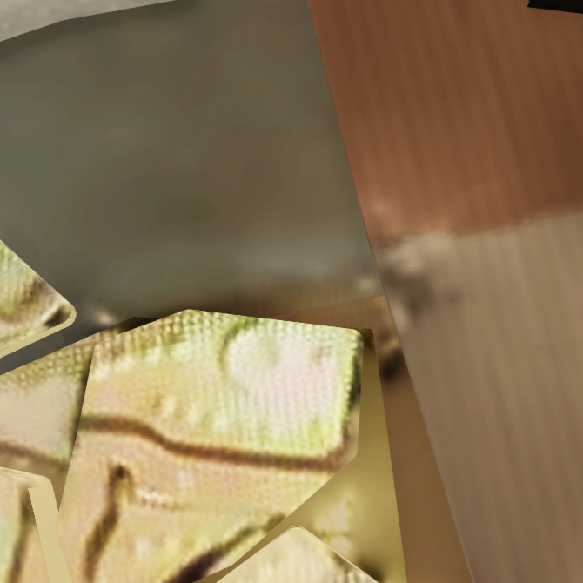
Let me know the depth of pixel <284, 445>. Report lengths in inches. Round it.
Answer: Around 6 inches
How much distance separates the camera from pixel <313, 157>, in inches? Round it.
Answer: Around 8 inches
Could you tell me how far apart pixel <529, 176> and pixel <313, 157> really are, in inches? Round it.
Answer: Around 2 inches
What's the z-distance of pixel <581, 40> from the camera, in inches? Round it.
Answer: Around 8 inches
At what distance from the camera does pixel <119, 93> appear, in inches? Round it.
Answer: Around 8 inches
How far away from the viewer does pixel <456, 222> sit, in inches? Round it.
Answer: Around 7 inches
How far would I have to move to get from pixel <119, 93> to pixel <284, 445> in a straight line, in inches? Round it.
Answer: Around 4 inches
